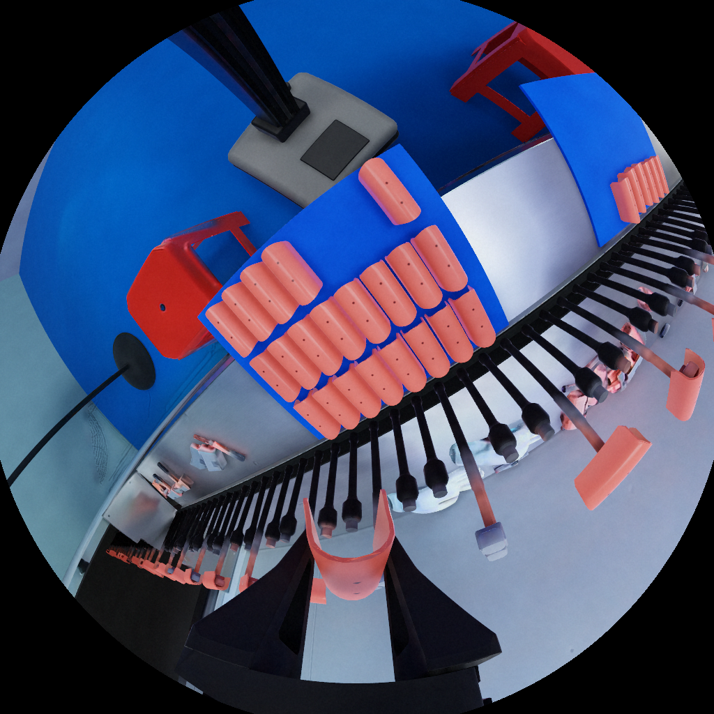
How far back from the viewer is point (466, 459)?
23.0 centimetres

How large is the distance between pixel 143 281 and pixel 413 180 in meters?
0.77

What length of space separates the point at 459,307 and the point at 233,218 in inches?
39.23

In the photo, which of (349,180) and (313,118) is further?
(313,118)

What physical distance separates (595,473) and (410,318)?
24.1 cm

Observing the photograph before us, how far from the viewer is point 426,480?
0.24m

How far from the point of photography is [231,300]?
26.5 cm

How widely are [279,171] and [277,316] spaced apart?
75.5cm

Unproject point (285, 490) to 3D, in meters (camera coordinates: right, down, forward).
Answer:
(-0.127, 0.237, 0.400)

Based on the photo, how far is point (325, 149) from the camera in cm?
66.0

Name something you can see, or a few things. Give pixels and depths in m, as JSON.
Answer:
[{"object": "black conveyor", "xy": [169, 543], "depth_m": 0.483}, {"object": "salmon-pink shell", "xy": [629, 451], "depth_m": 0.102}, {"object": "red stool", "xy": [169, 308], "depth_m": 0.597}]

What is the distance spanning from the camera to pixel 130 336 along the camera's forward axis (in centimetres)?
118.3

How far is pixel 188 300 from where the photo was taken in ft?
1.93

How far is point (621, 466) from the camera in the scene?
0.347 feet

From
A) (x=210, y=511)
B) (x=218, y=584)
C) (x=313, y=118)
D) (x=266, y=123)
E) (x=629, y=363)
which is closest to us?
(x=629, y=363)

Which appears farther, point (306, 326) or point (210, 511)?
point (210, 511)

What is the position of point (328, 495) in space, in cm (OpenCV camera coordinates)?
(-3.9, 19.3, 31.9)

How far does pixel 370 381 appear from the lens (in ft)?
1.03
